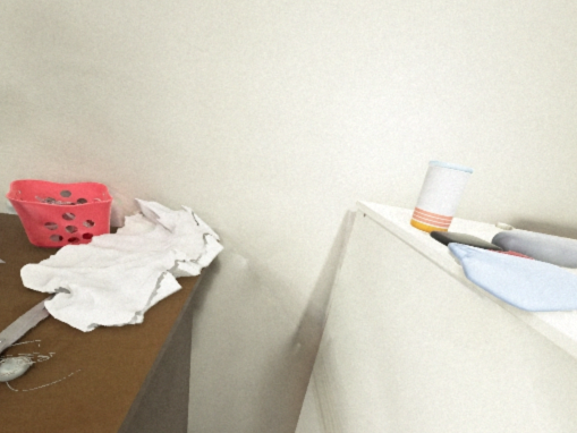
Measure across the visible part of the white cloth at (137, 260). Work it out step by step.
Actual size ~ 29.6 cm
Edge pixels: (50, 313), (202, 221)
Size in the image = sqrt((202 - 50)**2 + (313 - 221)**2) = 178 px
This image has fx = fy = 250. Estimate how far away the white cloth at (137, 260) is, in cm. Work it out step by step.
Distance from the camera = focal length * actual size / size in the image = 250 * 29.6 / 178 = 41.6 cm
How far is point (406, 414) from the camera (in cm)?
35.5
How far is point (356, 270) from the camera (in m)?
0.559
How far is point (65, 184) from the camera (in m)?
0.463
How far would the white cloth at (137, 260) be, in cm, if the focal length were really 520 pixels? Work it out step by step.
Distance from the camera = focal length * actual size / size in the image = 520 * 29.6 / 178 = 86.5 cm
